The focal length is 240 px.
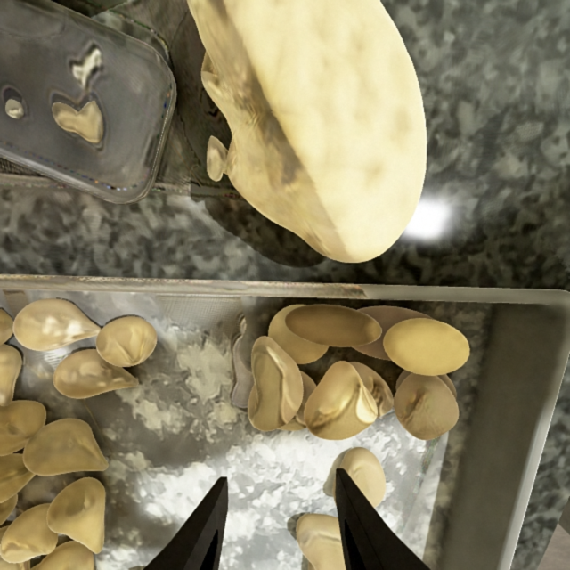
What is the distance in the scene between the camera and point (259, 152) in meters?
0.107

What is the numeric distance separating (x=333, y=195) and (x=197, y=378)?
152mm

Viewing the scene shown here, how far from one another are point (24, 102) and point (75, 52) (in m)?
0.043

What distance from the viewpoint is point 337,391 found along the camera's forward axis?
0.145m

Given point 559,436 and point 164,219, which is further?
point 559,436

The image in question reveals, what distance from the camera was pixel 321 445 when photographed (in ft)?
0.598

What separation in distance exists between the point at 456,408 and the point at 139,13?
30.0 cm

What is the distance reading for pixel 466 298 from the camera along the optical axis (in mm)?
128

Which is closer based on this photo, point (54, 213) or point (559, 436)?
point (54, 213)

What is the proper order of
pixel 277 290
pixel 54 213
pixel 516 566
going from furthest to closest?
pixel 516 566, pixel 54 213, pixel 277 290

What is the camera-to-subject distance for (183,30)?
0.144m

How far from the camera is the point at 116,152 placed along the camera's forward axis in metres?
0.150

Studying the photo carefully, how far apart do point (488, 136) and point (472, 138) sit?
0.033ft

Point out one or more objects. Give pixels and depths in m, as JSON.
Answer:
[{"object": "teardrop pastry", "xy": [88, 382], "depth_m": 0.148}, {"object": "plastic tub lid", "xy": [138, 118], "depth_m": 0.147}]

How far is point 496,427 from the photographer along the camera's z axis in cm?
16.1

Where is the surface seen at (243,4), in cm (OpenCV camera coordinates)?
(-1.7, -11.5, 9.9)

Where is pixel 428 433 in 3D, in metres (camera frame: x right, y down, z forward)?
(0.087, 0.090, 0.147)

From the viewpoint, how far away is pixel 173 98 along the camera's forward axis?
141mm
